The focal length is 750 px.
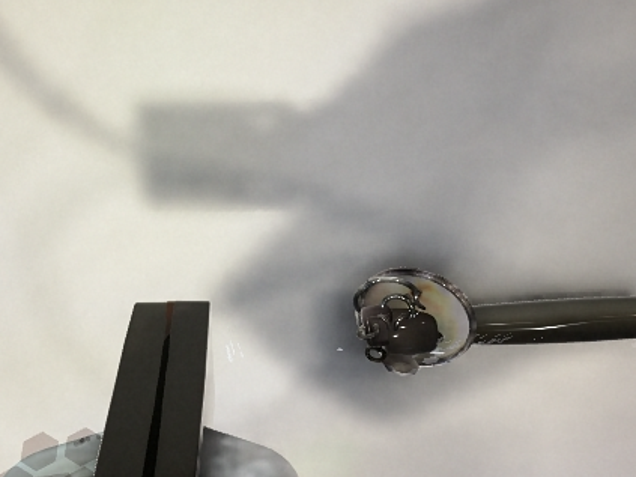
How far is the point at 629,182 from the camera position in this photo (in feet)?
0.609

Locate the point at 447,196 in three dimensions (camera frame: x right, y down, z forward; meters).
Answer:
(0.031, -0.010, 0.185)

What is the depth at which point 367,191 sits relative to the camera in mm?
182

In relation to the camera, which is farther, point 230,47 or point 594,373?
point 594,373

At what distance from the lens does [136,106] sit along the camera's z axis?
0.166m

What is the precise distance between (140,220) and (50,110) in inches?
1.36

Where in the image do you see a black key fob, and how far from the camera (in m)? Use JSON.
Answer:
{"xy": [400, 321], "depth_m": 0.193}

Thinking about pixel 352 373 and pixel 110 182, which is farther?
pixel 352 373

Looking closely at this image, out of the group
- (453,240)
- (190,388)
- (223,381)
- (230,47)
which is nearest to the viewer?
(190,388)

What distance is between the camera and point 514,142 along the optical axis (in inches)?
6.98

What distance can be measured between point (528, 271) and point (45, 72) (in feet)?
0.423

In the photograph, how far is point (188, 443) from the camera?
3.42 inches

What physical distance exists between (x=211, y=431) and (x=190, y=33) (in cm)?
9.4

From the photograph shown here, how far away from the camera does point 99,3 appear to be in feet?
0.499

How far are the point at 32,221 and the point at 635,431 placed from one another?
0.189m

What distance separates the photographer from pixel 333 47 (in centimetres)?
16.1

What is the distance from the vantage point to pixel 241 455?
0.090 metres

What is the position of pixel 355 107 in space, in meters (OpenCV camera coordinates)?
(0.008, -0.029, 0.170)
